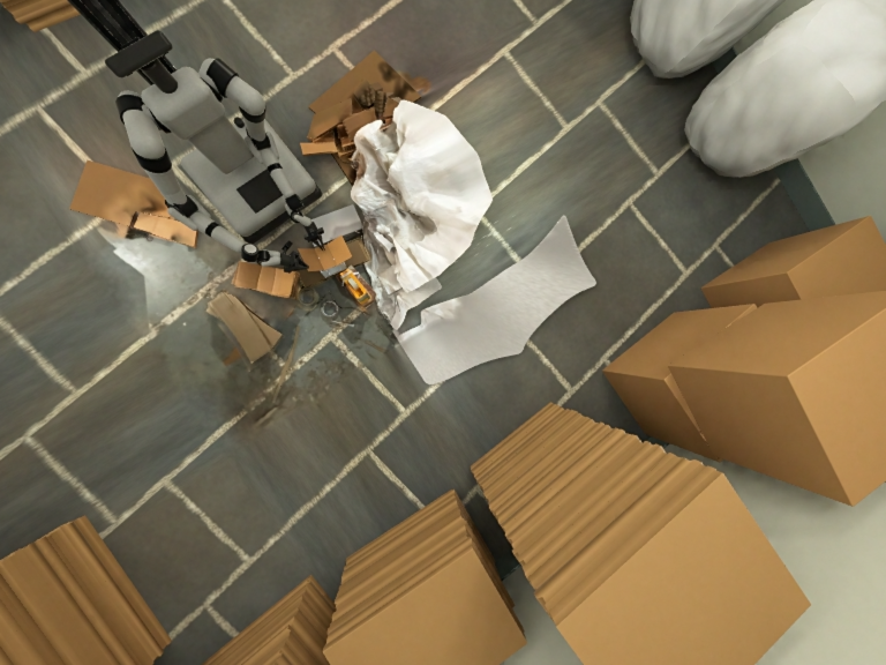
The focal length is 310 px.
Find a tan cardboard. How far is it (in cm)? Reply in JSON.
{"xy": [234, 320], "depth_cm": 166.4}
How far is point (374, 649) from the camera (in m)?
1.24
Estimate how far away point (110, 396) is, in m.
1.62
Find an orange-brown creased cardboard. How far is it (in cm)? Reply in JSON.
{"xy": [317, 261], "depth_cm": 159.7}
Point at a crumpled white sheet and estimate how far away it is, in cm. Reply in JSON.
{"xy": [436, 209], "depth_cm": 151.5}
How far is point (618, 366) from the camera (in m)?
1.89
